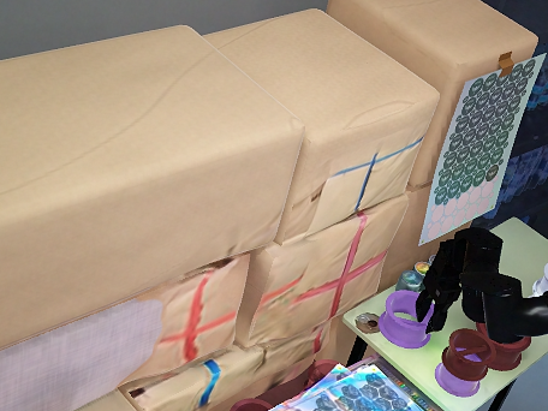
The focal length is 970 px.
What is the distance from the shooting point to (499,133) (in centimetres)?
245.2

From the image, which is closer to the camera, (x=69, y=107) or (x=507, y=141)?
(x=69, y=107)

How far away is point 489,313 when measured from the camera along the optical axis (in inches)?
74.39

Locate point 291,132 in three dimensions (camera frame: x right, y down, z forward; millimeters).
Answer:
(34, -140, 1878)

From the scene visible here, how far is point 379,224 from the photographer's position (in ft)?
7.526

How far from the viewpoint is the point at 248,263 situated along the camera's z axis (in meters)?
2.118

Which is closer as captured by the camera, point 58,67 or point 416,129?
point 58,67

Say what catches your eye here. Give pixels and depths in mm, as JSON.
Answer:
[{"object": "hanging sticker sheet", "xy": [486, 95], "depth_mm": 2286}, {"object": "strapped paper parcel", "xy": [347, 245], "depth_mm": 2254}]

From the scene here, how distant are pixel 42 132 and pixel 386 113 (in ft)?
2.408

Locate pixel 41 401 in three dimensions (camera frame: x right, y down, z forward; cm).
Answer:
(-46.0, 38.8, 191.9)

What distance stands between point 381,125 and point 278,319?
1.772ft

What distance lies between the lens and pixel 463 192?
8.153ft

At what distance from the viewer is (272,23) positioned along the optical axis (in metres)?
2.249

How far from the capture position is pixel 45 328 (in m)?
1.751

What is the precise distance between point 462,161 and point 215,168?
2.759 ft

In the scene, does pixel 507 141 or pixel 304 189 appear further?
pixel 507 141

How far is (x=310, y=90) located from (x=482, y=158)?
0.623m

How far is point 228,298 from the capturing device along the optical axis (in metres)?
2.137
